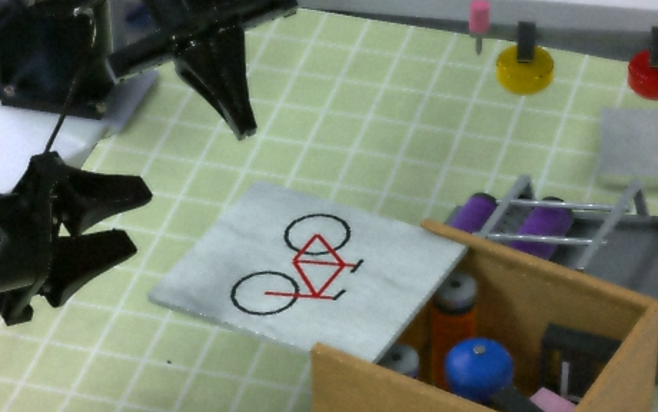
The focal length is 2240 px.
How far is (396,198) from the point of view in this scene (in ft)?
5.907

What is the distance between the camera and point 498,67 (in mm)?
1788

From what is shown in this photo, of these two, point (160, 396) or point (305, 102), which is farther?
point (305, 102)

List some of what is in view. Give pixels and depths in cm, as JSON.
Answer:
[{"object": "sliding lid", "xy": [325, 259], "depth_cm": 156.6}, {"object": "bell stand", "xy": [638, 136], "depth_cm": 183.5}, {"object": "yellow bell", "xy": [512, 63], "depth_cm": 178.6}]

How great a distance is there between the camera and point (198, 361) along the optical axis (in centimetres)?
165.5

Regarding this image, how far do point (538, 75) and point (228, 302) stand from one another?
0.377 metres

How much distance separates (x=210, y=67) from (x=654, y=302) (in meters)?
0.355

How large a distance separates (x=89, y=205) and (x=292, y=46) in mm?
535

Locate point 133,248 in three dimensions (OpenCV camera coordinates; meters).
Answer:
(-0.135, 0.029, 1.549)

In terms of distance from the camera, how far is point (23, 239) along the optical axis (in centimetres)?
146.2

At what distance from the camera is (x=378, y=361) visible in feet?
4.876

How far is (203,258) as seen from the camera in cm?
157.5

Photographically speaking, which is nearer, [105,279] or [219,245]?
[219,245]

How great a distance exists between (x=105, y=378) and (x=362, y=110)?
0.377 meters

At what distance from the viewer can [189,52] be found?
1592mm

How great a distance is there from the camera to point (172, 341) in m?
1.673

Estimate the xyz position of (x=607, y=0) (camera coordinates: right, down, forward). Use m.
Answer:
(0.249, -0.184, 2.018)
